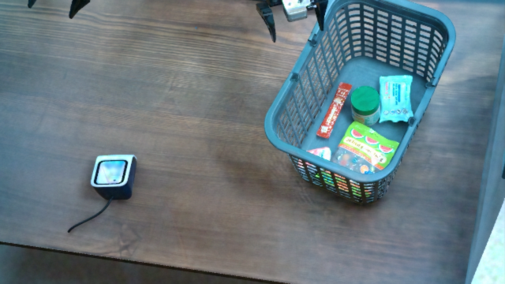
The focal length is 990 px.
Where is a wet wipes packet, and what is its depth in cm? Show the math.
Position in the image: (398, 108)
Endpoints: (380, 99), (410, 99)
Span in pixels = 410 - 380 = 30 px
Actual span ~ 7.1 cm
Depth = focal length * actual span / span in pixels = 990 * 7.1 / 30 = 234.3 cm
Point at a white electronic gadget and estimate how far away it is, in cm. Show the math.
Position in the image: (119, 173)
Endpoints: (114, 154), (114, 200)
Span in pixels = 200 - 154 = 46 px
Actual span ~ 10.9 cm
Depth = focal length * actual span / span in pixels = 990 * 10.9 / 46 = 234.6 cm
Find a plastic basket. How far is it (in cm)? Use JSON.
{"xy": [359, 65], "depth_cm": 243.4}
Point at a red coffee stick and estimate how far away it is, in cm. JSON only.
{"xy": [327, 121], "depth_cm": 236.1}
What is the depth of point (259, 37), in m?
2.537
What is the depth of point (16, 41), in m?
2.632
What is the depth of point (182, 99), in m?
2.488
